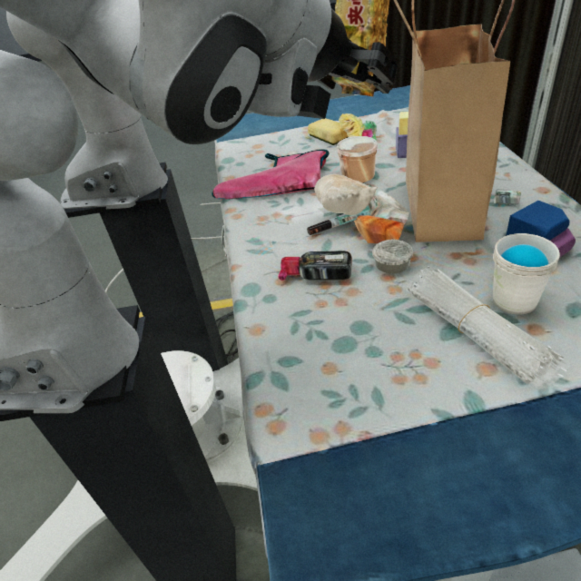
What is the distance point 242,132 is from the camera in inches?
48.11

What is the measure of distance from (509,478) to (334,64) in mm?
452

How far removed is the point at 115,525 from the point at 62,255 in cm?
53.0

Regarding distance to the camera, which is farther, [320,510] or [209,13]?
[320,510]

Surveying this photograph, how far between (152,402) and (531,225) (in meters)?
0.596

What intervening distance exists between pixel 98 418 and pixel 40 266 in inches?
9.21

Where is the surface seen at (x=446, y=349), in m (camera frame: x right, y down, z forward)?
(0.195, 0.073, 0.607)

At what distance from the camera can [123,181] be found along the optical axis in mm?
968

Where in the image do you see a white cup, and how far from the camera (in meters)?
[519, 295], 0.613 meters

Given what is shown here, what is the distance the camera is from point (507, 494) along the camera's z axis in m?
0.463

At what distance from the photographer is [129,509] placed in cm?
80.0

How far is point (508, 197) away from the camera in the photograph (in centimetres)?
82.7

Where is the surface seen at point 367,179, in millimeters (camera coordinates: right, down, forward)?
(150, -217, 949)

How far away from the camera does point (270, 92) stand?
0.467 meters

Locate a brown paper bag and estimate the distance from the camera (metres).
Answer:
(438,176), 0.713 metres

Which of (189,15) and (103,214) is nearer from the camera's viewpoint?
(189,15)

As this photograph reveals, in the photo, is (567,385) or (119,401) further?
(119,401)

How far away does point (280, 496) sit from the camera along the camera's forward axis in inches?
19.19

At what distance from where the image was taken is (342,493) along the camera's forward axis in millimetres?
482
